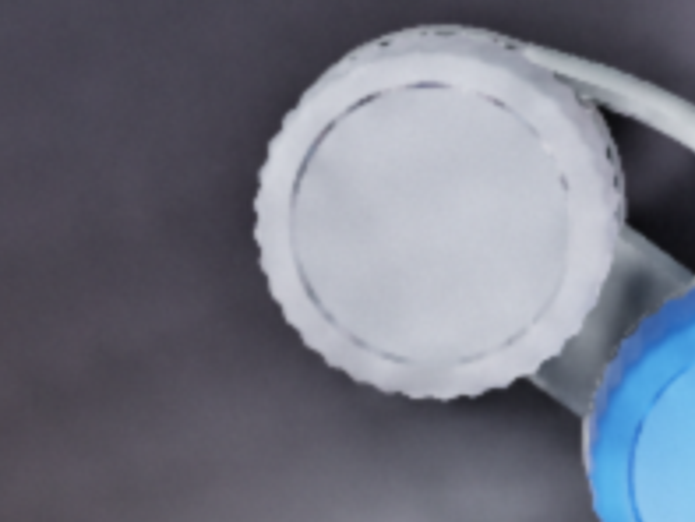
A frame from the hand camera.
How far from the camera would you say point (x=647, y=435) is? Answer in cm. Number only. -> 13.9
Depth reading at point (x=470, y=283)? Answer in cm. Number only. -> 13.9
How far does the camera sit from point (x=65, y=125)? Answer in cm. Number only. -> 15.7
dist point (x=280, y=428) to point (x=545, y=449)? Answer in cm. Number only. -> 2.4
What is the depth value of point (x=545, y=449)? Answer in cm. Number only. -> 15.5
